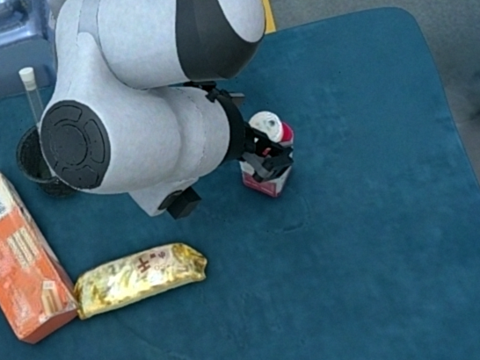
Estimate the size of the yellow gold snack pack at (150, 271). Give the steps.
Physical span: about 17.9 cm
Edges: (75, 297), (202, 254)
Span in pixels = sqrt((202 - 75)^2 + (297 - 254)^2) = 134 px
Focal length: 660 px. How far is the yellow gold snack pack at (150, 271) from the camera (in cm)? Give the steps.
Depth = focal length * physical span / span in pixels = 660 * 17.9 / 134 = 88.2 cm
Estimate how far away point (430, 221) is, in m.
0.877
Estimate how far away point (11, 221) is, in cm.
92.2
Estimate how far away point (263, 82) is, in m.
1.005
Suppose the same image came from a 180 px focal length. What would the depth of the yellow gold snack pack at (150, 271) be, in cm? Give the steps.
Depth = focal length * physical span / span in pixels = 180 * 17.9 / 134 = 24.0 cm
